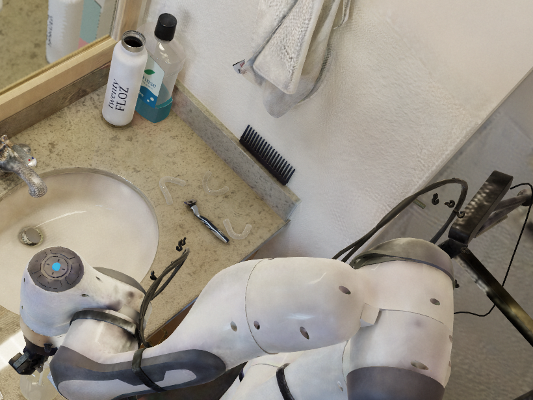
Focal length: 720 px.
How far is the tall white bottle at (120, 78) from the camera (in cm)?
159.8
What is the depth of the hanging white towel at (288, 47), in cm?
137.1
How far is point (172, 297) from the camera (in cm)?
155.3
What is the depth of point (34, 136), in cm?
163.7
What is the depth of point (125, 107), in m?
1.638
